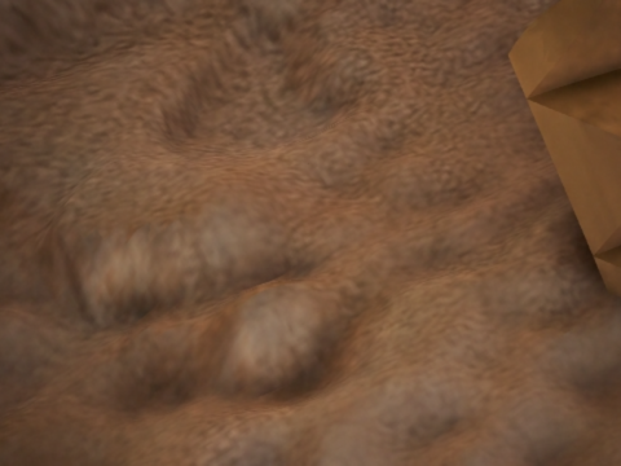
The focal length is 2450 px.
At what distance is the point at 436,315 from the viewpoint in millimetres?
450

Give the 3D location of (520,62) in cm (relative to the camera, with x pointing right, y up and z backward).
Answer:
(3.8, 3.0, -44.0)

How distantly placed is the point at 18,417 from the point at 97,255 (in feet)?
0.12

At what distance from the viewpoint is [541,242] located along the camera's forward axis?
46.0cm

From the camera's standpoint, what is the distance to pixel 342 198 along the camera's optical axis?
0.48m

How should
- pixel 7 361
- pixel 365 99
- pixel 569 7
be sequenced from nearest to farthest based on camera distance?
1. pixel 569 7
2. pixel 7 361
3. pixel 365 99

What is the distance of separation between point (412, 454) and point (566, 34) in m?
0.08

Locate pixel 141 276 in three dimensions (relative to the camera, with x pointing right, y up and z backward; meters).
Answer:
(-0.032, -0.008, -0.471)

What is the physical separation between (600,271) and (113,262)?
3.67 inches

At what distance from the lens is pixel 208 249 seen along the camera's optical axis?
1.542 feet

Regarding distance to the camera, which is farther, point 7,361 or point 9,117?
point 9,117

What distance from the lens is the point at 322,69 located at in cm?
50.8

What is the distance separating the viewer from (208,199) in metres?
0.47

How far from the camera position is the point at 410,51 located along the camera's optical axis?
50.9 centimetres

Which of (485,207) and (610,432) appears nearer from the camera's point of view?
(610,432)

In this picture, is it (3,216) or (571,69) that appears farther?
(3,216)

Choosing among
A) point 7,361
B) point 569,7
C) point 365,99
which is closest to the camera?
point 569,7

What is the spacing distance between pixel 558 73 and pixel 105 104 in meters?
0.11

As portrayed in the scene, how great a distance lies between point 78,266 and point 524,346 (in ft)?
0.29

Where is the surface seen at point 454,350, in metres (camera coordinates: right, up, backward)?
(0.026, -0.021, -0.445)

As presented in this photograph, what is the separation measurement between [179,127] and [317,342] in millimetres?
68

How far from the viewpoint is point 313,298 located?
0.46m

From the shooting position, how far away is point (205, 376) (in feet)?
1.50
